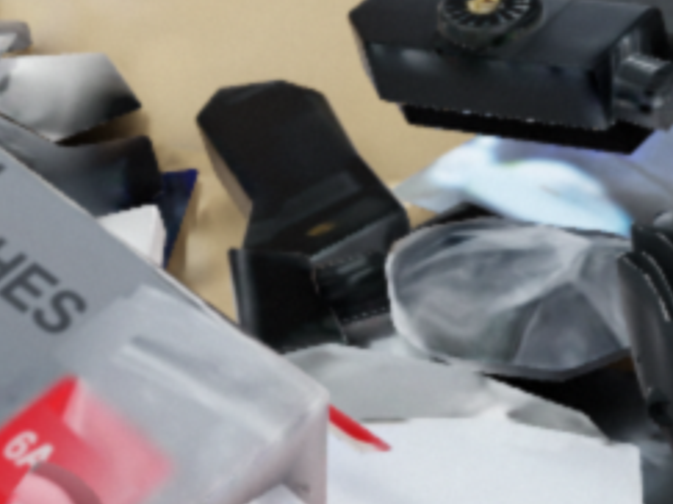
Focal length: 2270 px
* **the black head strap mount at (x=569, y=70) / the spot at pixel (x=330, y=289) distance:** 0.069 m.
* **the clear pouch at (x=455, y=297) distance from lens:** 0.457 m.
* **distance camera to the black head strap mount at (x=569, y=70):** 0.453 m.
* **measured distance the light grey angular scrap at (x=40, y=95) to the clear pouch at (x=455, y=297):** 0.172 m.
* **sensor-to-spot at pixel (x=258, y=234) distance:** 0.509 m.
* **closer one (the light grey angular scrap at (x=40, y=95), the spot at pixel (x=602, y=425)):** The spot at pixel (x=602, y=425).
